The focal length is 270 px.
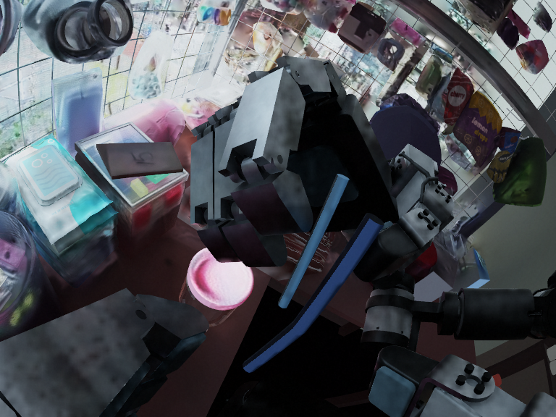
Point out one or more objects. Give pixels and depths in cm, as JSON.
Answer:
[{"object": "rectangular card", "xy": [129, 166], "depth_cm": 30.9}, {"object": "long blue strip", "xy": [352, 247], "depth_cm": 11.9}, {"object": "teal wipes pack", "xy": [48, 187], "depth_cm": 23.3}]

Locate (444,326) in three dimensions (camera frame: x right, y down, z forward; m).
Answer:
(0.211, 0.149, 0.276)

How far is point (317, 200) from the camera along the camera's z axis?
0.800 ft

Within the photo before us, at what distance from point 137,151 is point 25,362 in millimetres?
355

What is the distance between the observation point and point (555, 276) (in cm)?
25.7

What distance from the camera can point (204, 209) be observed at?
176mm

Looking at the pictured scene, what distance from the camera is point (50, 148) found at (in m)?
0.263

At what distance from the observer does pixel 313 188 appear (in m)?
0.234

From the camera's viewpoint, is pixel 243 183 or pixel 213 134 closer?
pixel 243 183

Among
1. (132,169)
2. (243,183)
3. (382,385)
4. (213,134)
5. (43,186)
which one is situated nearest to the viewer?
(382,385)

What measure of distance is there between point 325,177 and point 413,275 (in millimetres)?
399

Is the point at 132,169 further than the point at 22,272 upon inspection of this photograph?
Yes

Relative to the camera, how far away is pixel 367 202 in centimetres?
22.9

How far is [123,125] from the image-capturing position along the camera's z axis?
14.14 inches

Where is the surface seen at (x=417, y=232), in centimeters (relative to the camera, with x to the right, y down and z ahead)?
(7.0, 1.2, 12.3)

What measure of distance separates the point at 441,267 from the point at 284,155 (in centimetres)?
59.0

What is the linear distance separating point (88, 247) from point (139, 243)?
89 millimetres

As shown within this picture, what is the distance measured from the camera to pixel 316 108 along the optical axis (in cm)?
18.5
